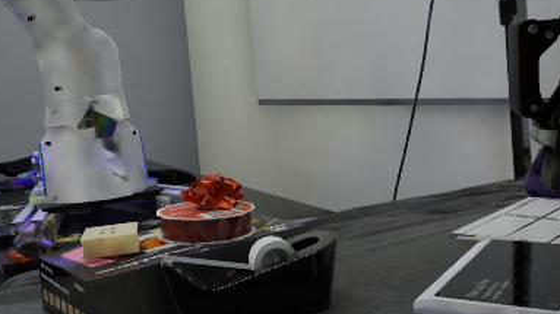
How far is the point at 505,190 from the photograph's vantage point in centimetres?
100.9

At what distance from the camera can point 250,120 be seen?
2.204m

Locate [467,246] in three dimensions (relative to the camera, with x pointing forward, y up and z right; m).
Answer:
(0.759, -0.102, 0.213)

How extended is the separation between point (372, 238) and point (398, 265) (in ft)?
0.370

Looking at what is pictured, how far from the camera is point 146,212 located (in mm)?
998

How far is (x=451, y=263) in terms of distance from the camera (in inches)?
27.53

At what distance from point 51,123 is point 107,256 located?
375mm

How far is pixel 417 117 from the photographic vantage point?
56.85 inches

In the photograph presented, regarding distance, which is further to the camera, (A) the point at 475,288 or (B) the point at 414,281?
(B) the point at 414,281

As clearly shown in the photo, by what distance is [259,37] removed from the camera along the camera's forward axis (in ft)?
6.762

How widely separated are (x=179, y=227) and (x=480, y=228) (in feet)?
1.259

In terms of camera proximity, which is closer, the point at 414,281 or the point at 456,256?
the point at 414,281

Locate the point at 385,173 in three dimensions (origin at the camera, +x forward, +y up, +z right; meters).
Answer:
(1.573, -0.039, 0.248)

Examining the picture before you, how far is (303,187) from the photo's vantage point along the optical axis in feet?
6.365

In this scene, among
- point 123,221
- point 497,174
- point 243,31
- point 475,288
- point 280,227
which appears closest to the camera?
point 475,288

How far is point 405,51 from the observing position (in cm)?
144.6

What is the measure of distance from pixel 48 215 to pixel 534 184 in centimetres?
68.5
